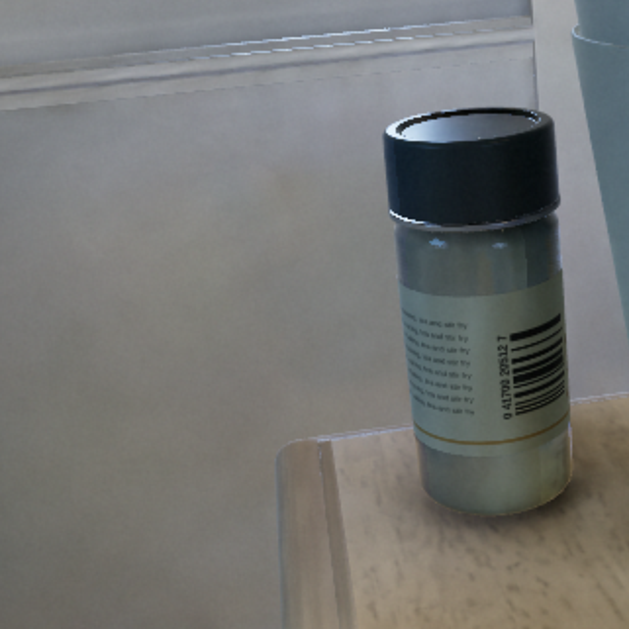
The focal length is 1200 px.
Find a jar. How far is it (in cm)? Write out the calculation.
Position in the image: (443, 193)
Edge pixels: (467, 108), (495, 515)
Apparent span = √((495 − 467)² + (515 − 108)²) = 408 px
Physical span ≈ 10.8 cm
Distance = focal length × physical span ÷ apparent span = 1200 × 10.8 ÷ 408 = 31.8 cm
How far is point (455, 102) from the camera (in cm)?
135.8
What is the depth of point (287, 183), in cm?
135.4
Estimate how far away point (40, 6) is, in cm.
125.1
